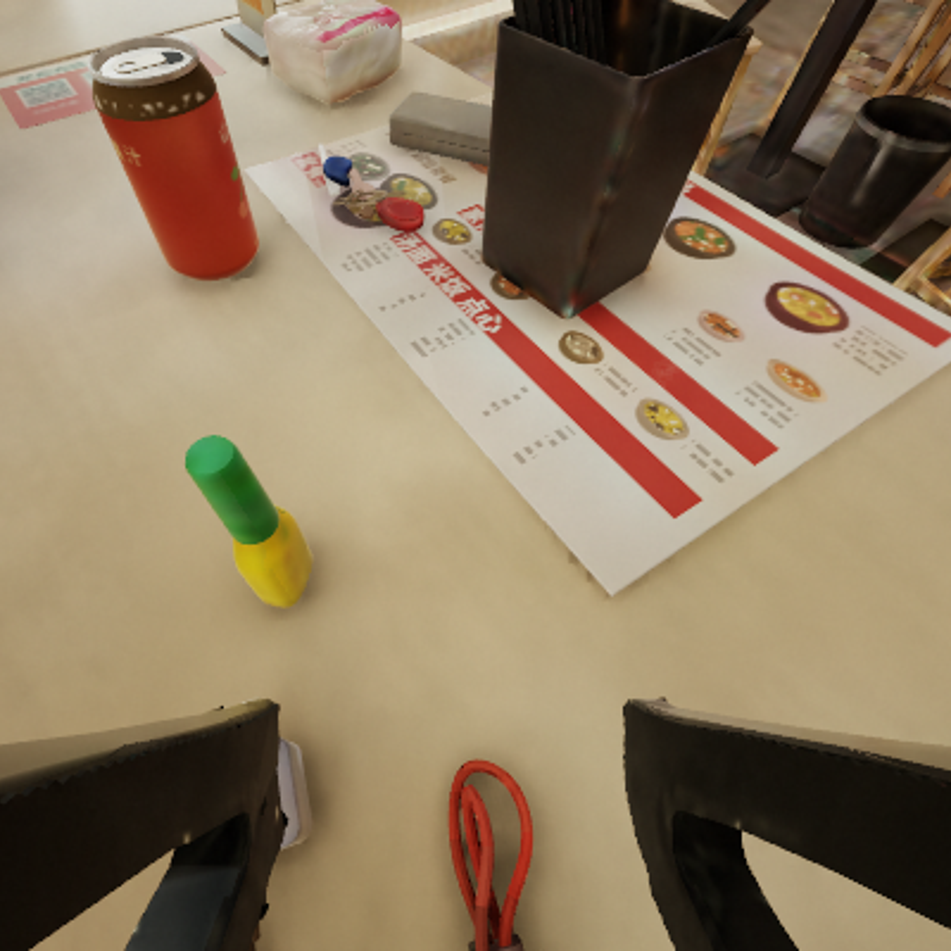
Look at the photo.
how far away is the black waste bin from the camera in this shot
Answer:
approximately 1330mm
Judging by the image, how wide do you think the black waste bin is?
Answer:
approximately 255mm
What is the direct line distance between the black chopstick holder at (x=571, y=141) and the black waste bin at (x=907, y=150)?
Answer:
approximately 1733mm
